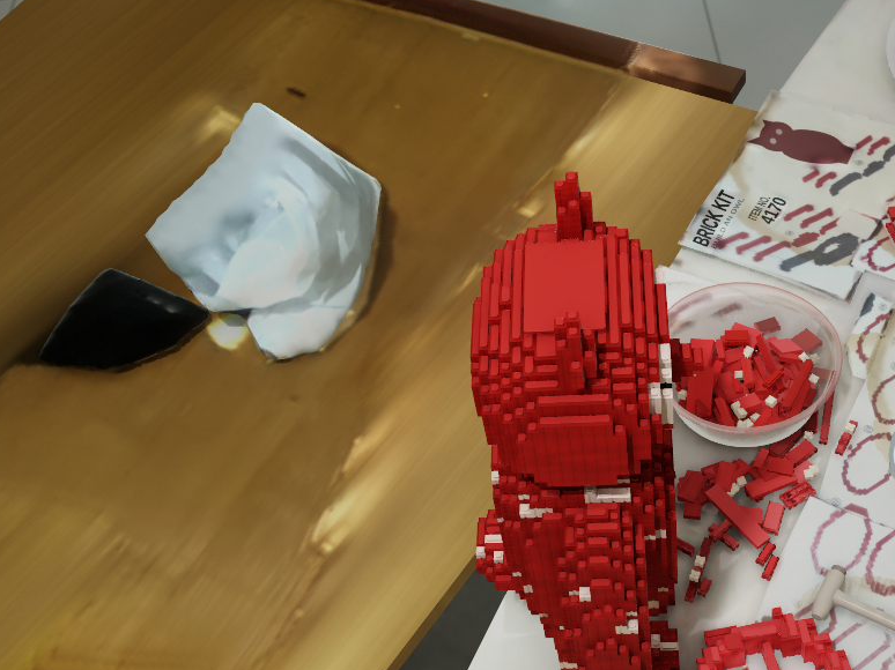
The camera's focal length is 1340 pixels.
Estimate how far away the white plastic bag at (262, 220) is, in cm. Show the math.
Actual span ≈ 28.7 cm
Endpoints: (204, 172), (356, 297)
Span in pixels = sqrt((356 - 204)^2 + (297 - 172)^2) = 197 px
Distance = focal length * actual span / span in pixels = 1340 * 28.7 / 197 = 195.2 cm
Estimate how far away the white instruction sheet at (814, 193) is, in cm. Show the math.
Actual span ≈ 19.1 cm
Endpoints: (734, 157), (878, 223)
Span in pixels = sqrt((878 - 734)^2 + (223 - 157)^2) = 158 px
Distance = focal length * actual span / span in pixels = 1340 * 19.1 / 158 = 162.0 cm
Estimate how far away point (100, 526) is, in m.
1.772
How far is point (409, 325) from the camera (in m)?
1.934
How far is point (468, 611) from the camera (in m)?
2.123
